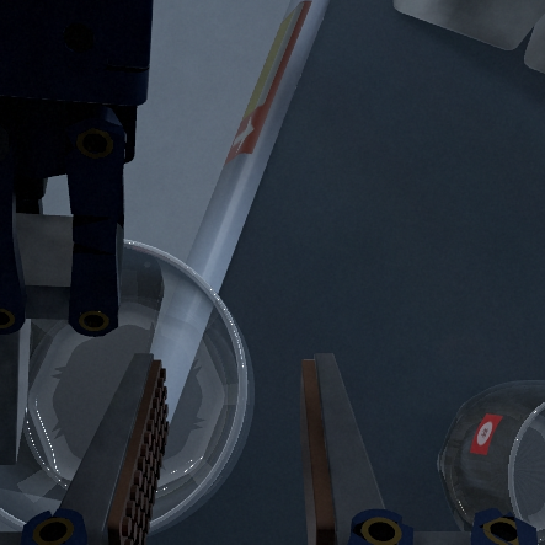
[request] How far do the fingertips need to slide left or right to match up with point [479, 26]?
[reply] Roughly 0.129 meters right for point [479, 26].
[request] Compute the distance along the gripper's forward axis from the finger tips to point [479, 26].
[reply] Looks like 0.287 meters.
